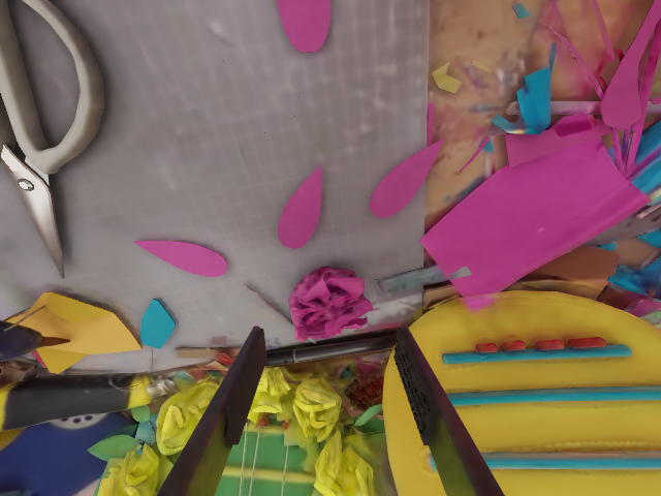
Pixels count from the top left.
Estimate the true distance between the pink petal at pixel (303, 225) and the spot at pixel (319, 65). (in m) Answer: approx. 0.095 metres
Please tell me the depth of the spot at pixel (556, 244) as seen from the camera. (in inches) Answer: approx. 6.8 inches
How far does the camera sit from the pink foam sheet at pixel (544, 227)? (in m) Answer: approx. 0.172 metres
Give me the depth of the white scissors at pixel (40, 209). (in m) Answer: approx. 0.141 metres
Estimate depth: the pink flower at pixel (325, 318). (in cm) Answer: approx. 17.1 centimetres
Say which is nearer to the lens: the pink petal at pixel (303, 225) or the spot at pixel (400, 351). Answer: the spot at pixel (400, 351)
